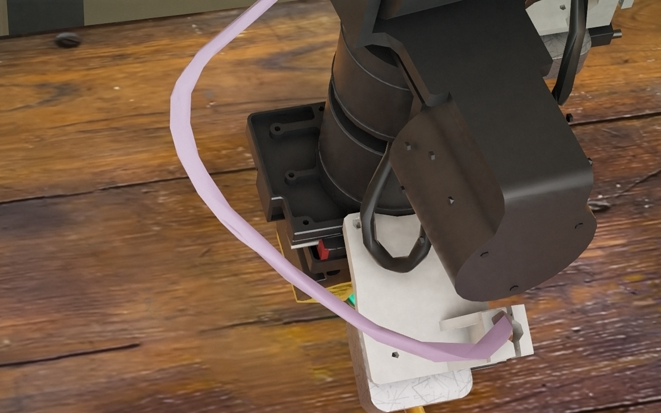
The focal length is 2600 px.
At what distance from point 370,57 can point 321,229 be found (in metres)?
0.100

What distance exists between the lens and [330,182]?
1.029 m

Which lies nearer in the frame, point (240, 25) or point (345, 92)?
point (240, 25)

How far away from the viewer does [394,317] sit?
3.304 ft

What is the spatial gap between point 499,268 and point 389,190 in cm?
9.2

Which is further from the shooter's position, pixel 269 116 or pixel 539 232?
pixel 269 116

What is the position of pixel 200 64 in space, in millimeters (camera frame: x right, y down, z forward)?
(-43, -47, 856)

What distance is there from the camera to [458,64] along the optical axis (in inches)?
36.24

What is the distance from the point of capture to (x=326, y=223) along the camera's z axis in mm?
1024

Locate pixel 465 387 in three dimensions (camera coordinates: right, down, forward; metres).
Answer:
(0.053, 0.071, 1.017)

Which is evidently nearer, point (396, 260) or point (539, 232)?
point (539, 232)

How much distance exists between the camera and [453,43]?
92.5cm

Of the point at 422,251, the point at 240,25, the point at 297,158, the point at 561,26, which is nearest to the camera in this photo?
the point at 240,25

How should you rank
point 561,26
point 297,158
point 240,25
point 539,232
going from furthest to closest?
1. point 561,26
2. point 297,158
3. point 539,232
4. point 240,25

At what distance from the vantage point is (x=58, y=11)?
1.423m

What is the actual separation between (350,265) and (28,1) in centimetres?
45.7

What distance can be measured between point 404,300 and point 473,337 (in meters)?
0.030

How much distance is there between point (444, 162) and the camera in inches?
36.43

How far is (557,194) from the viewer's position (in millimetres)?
903

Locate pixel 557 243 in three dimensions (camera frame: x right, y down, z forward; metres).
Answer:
(0.082, 0.013, 0.934)

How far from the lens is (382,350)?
39.54 inches

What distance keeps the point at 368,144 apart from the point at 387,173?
1.4 cm

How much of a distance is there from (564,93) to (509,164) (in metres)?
0.058
